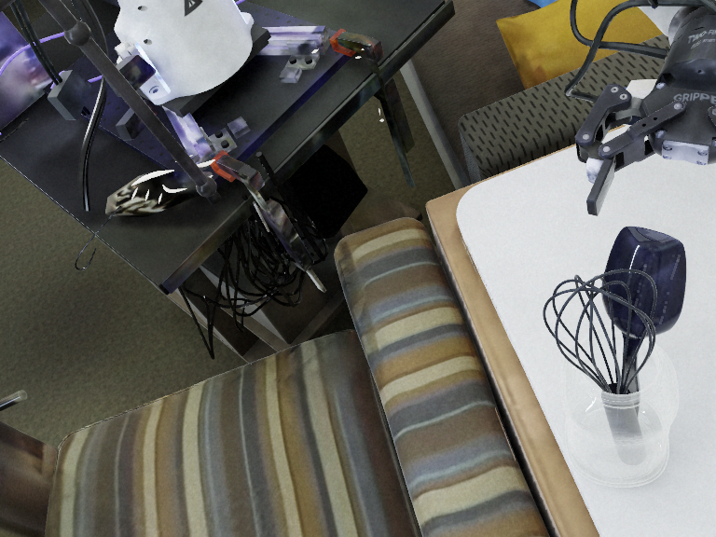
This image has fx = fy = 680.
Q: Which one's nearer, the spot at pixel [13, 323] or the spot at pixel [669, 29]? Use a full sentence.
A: Measured from the camera, the closer of the spot at pixel [13, 323] and the spot at pixel [669, 29] is the spot at pixel [669, 29].
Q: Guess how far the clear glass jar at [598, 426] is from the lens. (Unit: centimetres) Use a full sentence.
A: The distance between the lens and the clear glass jar at [598, 426] is 48.6cm.
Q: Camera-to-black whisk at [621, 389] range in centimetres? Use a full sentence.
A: From where the picture was taken, the black whisk at [621, 389] is about 50.2cm away.
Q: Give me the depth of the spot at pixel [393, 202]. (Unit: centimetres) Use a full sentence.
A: The spot at pixel [393, 202] appears at a camera distance of 138.2cm.
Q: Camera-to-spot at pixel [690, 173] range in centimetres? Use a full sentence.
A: The scene depth at the spot at pixel [690, 173] is 74.4cm.
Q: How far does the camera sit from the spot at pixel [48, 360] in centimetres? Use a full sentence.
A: Looking through the camera, the spot at pixel [48, 360] is about 180.1cm away.
